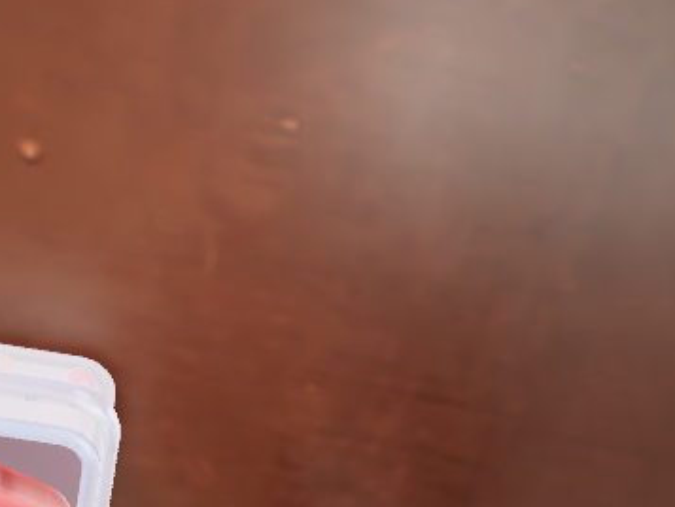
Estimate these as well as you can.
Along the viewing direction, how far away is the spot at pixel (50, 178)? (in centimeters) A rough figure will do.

15 cm

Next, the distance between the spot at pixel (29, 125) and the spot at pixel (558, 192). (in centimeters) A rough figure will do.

6 cm

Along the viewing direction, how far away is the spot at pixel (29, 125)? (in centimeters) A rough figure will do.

14 cm

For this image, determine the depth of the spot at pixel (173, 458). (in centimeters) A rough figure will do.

16 cm

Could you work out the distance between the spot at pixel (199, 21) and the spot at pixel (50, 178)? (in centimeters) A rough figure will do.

3 cm

